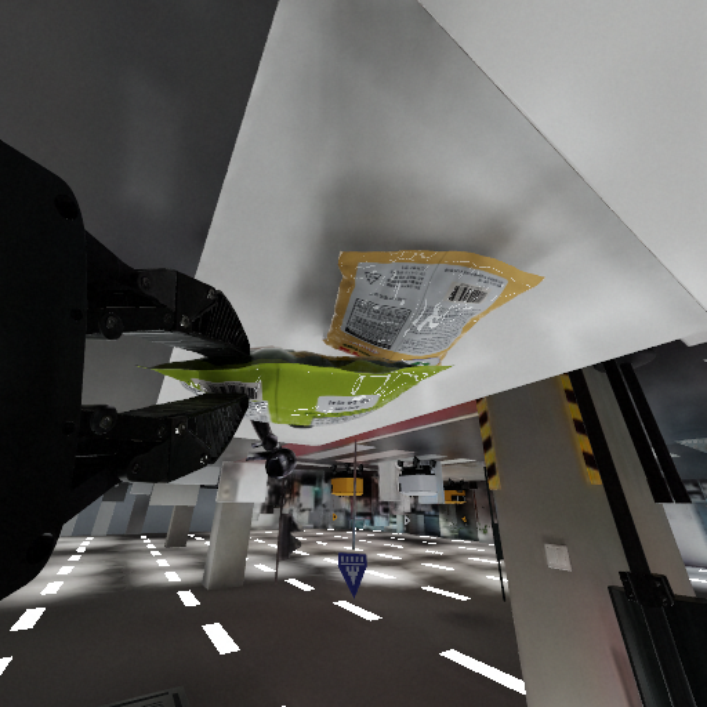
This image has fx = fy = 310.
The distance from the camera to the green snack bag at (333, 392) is 20 centimetres.
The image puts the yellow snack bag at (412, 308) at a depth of 29 centimetres.
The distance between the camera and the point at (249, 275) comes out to 33 centimetres.
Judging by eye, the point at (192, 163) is 96 centimetres from the camera.
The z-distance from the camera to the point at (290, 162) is 22 centimetres.
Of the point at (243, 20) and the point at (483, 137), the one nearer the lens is the point at (483, 137).
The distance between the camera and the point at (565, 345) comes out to 46 centimetres.
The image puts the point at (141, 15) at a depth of 67 centimetres.
